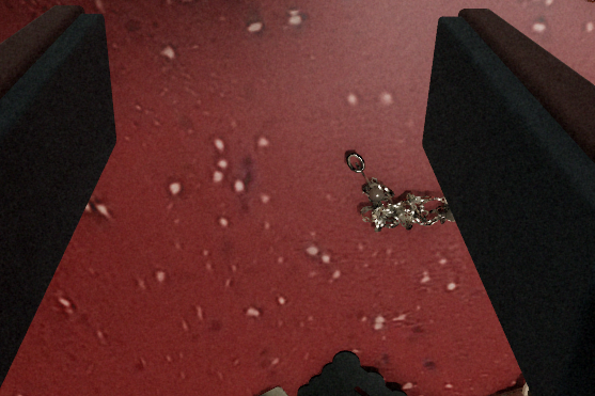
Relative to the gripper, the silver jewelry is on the right.
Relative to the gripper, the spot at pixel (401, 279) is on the right.
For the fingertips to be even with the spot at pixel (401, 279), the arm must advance 8.7 cm.
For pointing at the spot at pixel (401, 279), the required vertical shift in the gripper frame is down.
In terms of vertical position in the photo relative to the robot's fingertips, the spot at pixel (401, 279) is further down.
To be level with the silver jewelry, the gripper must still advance 8.2 cm.
